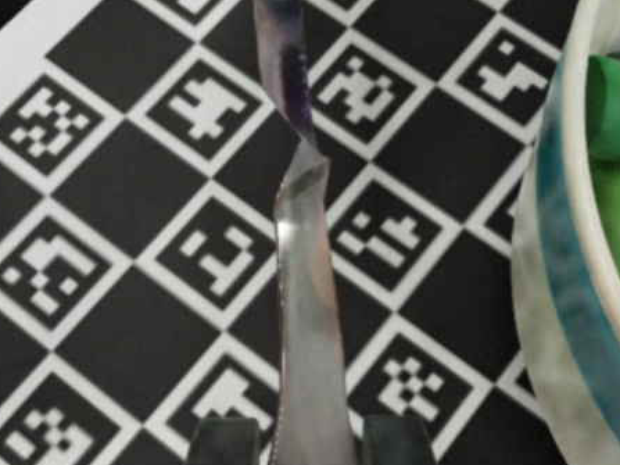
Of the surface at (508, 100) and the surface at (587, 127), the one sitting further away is the surface at (508, 100).
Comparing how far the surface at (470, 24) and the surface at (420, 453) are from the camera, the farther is the surface at (470, 24).
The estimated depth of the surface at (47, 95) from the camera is 0.202 m.
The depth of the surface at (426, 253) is 0.190 m.
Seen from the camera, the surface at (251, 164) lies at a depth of 0.196 m.
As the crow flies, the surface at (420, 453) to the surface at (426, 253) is 0.076 m.
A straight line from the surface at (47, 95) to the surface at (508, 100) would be 0.084 m long.
